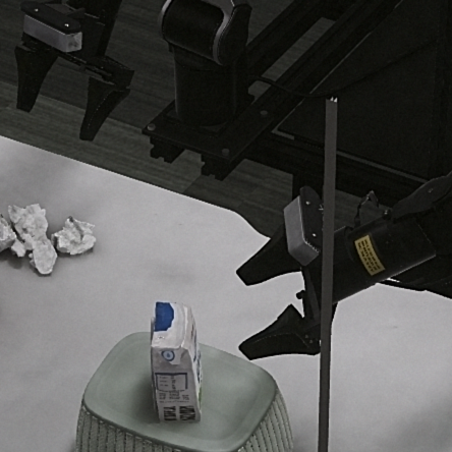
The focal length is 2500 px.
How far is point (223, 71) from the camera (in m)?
2.97
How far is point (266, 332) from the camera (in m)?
2.39
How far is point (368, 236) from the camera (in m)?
2.38
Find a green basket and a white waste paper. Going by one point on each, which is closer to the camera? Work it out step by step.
Green basket: pixel (108, 395), depth: about 253.7 cm
White waste paper: pixel (83, 239), depth: about 288.5 cm
Depths: 253.7 < 288.5
Closer: green basket
